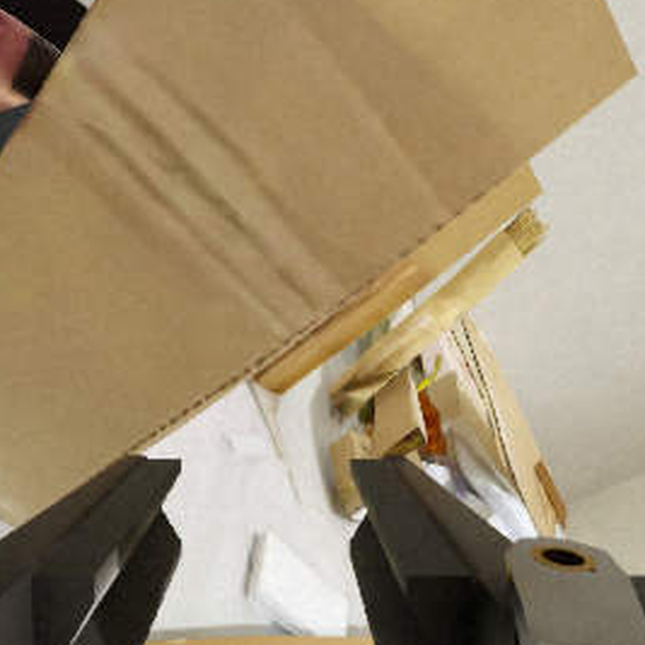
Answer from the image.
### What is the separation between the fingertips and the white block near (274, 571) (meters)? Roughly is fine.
Looks like 0.29 m.

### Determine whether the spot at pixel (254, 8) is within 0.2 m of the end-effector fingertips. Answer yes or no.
Yes

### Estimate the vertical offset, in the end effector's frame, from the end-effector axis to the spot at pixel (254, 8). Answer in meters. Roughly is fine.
Go 0.11 m up.

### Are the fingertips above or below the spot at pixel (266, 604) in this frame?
The fingertips appear above the spot at pixel (266, 604) in the frame.

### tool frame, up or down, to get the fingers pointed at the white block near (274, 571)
The gripper should go down.

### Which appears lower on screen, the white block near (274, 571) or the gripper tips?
In the photo, the white block near (274, 571) appears lower than the gripper tips.

